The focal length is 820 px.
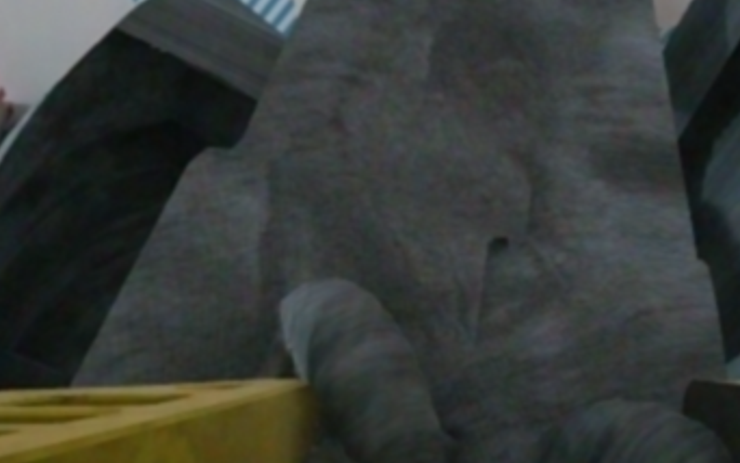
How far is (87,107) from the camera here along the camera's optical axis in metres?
0.19

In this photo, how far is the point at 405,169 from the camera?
11.7 cm

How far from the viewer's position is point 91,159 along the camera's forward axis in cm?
20.4

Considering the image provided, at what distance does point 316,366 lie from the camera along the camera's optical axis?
8.1cm

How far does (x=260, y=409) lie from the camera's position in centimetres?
6.2

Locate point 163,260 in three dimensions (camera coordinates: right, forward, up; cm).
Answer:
(-2.5, 10.3, -0.3)

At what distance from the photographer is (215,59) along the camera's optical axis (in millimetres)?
180

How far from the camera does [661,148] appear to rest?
0.13 metres

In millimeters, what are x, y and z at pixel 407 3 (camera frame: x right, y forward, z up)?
(7, 139, 39)

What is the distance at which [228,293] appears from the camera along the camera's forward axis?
0.10m

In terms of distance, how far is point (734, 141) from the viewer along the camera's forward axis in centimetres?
18.5

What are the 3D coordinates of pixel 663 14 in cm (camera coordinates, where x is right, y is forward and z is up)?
(19.0, 50.8, 14.0)
